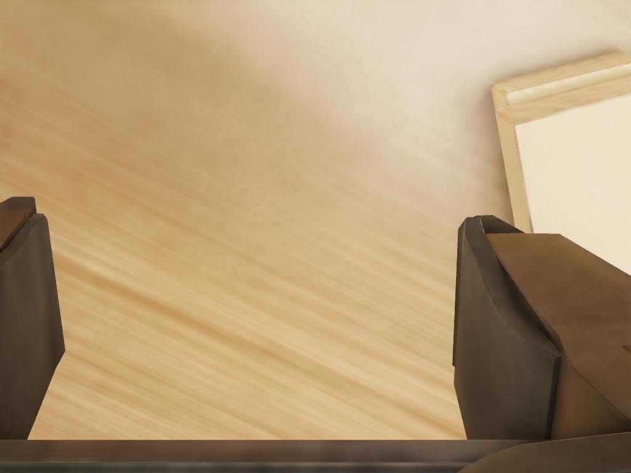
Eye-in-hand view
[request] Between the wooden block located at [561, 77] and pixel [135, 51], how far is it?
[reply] 3.6 inches
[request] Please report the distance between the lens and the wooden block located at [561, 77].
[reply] 6.1 inches
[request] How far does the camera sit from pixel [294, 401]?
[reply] 7.8 inches
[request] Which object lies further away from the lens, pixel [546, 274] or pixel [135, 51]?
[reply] Pixel [135, 51]
